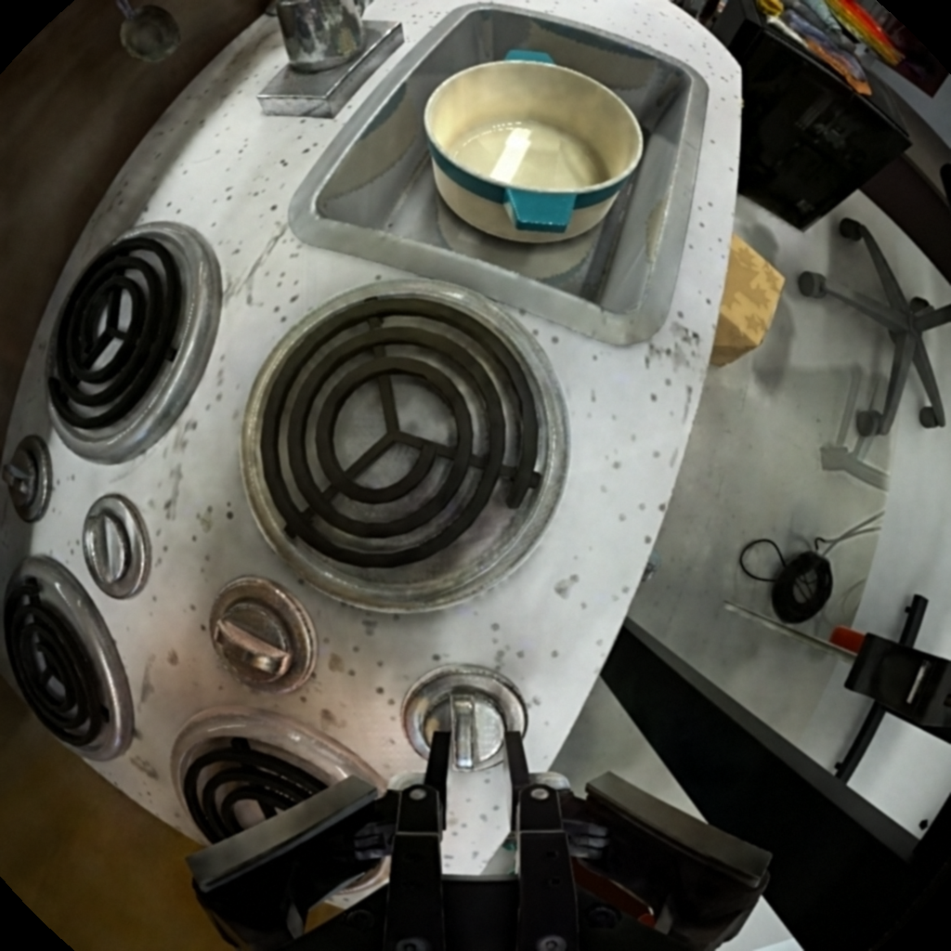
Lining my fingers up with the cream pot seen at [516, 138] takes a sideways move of 0.03 m right.
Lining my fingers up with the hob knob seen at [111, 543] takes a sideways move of 0.17 m left.
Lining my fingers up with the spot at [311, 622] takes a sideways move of 0.07 m left.
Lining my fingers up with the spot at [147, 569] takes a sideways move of 0.16 m left.
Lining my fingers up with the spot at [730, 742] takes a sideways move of 0.20 m right.
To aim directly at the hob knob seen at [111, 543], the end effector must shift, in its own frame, up.
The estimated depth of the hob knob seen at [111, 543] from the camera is 0.15 m.
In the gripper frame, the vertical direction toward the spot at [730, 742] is down.
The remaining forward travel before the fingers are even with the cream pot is 0.08 m.
